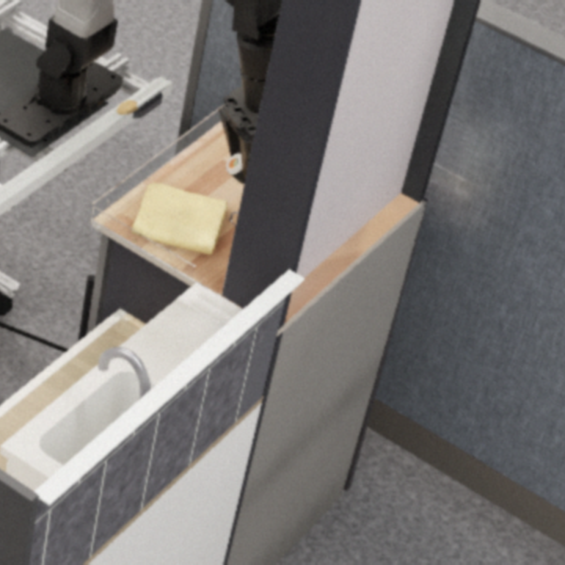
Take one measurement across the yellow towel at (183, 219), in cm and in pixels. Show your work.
Real span ≈ 10.4 cm
Edge pixels: (141, 208), (221, 229)
Span in the image = √((221 − 141)² + (229 − 208)²) = 83 px
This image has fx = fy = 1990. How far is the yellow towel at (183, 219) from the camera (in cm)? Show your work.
Distance from the camera = focal length × real span ÷ span in the image = 1990 × 10.4 ÷ 83 = 249.3 cm
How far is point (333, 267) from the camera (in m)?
2.468
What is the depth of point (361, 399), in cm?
282.2
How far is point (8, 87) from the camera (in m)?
2.672
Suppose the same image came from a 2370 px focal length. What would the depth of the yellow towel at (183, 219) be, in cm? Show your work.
Distance from the camera = focal length × real span ÷ span in the image = 2370 × 10.4 ÷ 83 = 297.0 cm
